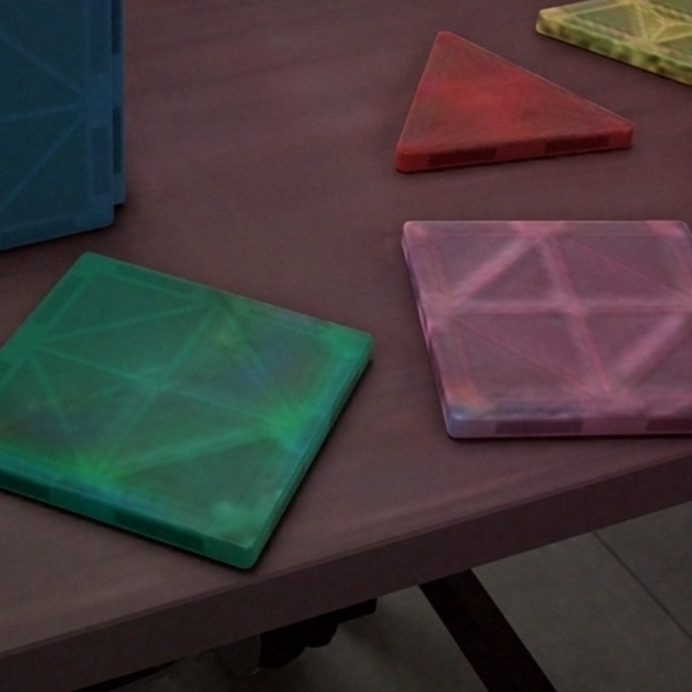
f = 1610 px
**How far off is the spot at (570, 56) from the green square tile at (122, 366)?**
About 20.5 centimeters, straight-line.

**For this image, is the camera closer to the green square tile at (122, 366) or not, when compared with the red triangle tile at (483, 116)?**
Yes.

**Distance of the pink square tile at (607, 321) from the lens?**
Close to 38.4 centimeters.

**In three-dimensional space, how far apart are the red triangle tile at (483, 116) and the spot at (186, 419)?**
Around 15.2 centimeters.

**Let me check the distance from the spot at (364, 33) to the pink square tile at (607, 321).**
15.5 centimeters or so.

